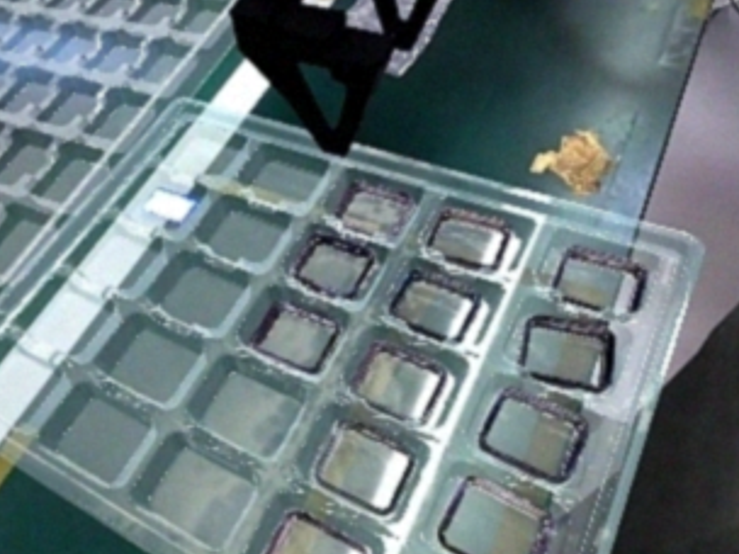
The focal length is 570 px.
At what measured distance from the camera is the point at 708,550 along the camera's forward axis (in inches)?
11.89

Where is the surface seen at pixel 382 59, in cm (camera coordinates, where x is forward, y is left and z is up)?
(24.0, -0.2, 8.4)

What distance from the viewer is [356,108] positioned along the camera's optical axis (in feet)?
0.883

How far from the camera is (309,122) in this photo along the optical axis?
0.296 metres

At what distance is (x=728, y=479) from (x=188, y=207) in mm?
372

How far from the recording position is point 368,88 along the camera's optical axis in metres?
0.250

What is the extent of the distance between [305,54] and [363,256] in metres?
0.175

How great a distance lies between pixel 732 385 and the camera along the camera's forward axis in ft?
1.186

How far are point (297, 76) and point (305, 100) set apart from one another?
0.038 ft

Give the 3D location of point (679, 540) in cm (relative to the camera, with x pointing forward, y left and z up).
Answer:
(33.2, -16.5, -14.6)

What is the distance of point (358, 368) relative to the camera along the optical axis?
0.341 metres

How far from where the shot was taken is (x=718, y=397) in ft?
1.227

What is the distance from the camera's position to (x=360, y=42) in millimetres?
245
